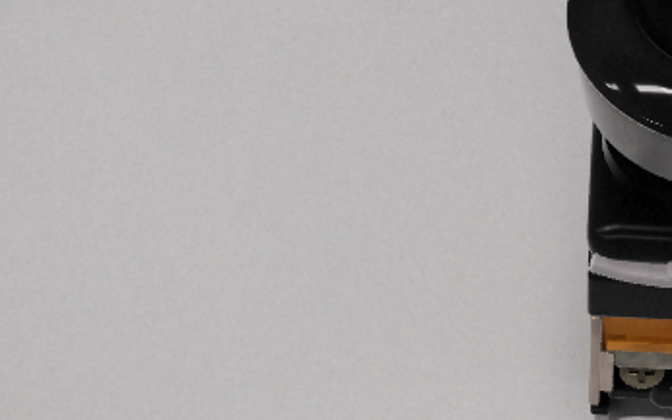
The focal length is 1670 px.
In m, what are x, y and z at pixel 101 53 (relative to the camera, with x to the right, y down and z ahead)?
(-0.035, -0.024, 0.253)

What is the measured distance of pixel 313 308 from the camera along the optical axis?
0.224 metres

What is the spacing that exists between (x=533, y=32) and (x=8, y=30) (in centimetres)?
8.0

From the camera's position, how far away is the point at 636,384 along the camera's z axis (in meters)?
0.201

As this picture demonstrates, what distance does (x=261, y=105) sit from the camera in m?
0.244

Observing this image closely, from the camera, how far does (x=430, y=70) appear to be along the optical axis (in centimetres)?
24.4

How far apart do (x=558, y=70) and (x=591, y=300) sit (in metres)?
0.064

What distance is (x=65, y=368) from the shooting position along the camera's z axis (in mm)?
224

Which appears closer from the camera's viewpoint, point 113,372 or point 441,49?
point 113,372

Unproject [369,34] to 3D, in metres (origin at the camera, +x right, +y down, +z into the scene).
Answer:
(0.005, -0.026, 0.249)

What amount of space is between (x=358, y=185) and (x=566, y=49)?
0.038m

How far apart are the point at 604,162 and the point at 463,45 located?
6.8 cm

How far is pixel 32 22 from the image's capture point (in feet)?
0.847

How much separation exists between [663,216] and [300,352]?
62mm

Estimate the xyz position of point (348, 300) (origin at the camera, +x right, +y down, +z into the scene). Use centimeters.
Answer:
(0.2, 1.2, 22.4)

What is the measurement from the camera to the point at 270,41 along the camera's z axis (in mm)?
251

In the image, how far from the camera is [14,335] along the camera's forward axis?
227 mm

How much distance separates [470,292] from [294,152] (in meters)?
0.035

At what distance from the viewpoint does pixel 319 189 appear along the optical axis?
0.770ft
